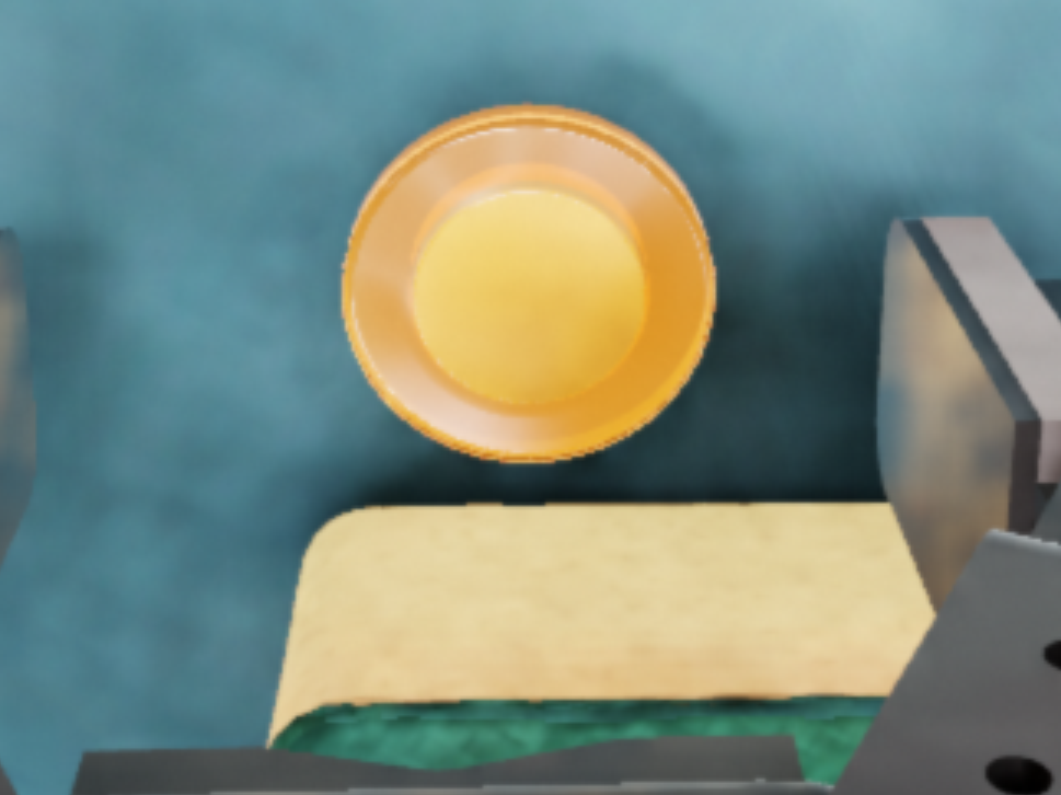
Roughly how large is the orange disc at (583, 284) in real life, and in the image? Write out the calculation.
True size ≈ 2.9 cm
Opposite edges: (341, 284), (715, 284)
Size in the image = 715 − 341 = 374 px
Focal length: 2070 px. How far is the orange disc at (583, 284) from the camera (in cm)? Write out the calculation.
Depth = focal length × true size / size in the image = 2070 × 2.9 / 374 = 16.1 cm
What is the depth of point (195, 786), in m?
0.09
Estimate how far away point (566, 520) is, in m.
0.17
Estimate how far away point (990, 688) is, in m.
0.08
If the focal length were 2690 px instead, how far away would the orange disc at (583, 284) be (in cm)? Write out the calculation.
Depth = focal length × true size / size in the image = 2690 × 2.9 / 374 = 20.9 cm
